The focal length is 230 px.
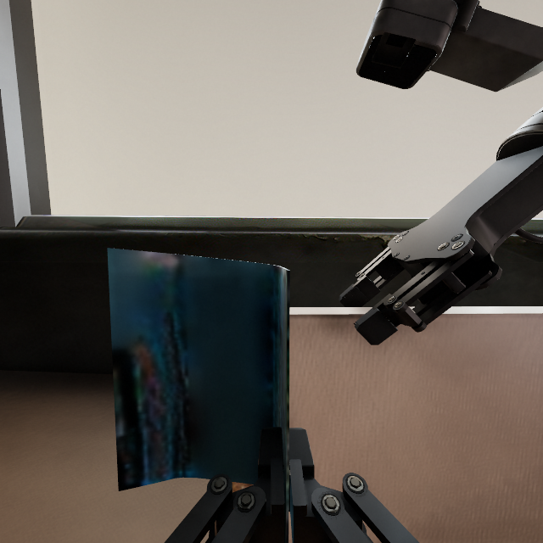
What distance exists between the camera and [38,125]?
0.695 m

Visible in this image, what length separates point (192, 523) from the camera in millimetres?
60

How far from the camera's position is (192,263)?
0.111 meters

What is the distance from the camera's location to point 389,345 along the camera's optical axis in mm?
168

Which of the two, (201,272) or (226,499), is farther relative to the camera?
(201,272)

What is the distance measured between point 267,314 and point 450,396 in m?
0.165

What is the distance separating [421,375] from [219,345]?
15.2 cm

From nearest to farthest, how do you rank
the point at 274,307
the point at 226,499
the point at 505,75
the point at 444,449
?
1. the point at 226,499
2. the point at 274,307
3. the point at 505,75
4. the point at 444,449

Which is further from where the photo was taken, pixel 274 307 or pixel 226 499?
pixel 274 307

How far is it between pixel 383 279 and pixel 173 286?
0.555ft

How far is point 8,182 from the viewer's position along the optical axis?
23.33 inches

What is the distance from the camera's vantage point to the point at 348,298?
0.199 m

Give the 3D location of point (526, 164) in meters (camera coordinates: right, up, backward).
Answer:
(0.145, 0.061, -0.132)

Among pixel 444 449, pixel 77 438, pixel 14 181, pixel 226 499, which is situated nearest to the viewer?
pixel 226 499

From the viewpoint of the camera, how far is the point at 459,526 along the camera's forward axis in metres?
0.183

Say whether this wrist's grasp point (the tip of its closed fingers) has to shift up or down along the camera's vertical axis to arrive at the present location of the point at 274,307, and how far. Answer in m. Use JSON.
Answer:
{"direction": "up", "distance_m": 0.053}

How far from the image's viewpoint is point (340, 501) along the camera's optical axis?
0.215 ft

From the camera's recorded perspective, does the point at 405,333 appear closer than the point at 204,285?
No

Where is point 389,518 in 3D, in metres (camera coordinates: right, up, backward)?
(0.031, -0.065, -0.061)

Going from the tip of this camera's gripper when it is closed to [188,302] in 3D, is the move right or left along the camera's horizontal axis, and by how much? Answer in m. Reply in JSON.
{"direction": "left", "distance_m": 0.045}

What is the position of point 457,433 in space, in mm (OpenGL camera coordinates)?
(140, -122, -175)

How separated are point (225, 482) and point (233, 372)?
1.84 inches

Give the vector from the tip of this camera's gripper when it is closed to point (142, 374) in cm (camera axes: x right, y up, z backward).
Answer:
(-6.6, 2.2, -0.7)

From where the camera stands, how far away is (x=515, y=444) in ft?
0.578

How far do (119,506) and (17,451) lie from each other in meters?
0.205

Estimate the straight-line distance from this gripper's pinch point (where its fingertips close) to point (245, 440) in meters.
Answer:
0.029

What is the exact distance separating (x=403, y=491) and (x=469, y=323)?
139 millimetres
